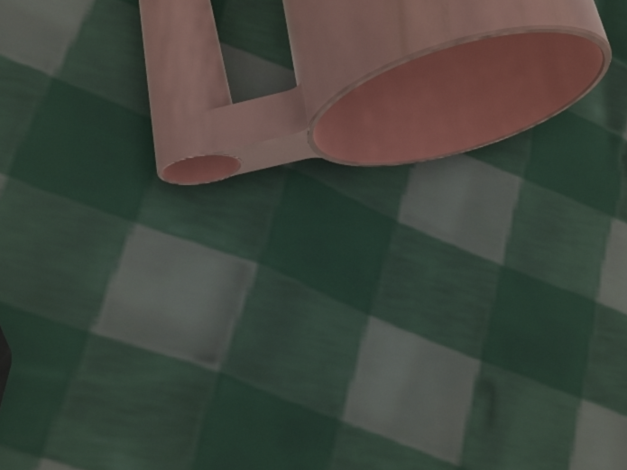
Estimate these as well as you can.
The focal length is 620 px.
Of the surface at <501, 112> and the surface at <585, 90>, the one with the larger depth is the surface at <501, 112>.
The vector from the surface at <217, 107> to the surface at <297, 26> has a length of 2.9 centimetres.
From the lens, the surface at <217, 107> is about 15.9 centimetres away.
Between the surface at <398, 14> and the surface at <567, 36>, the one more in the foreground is the surface at <398, 14>.
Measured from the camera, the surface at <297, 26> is 15.0 centimetres away.
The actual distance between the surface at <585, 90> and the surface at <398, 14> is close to 6.4 centimetres.
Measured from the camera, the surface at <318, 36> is 14.0 centimetres away.
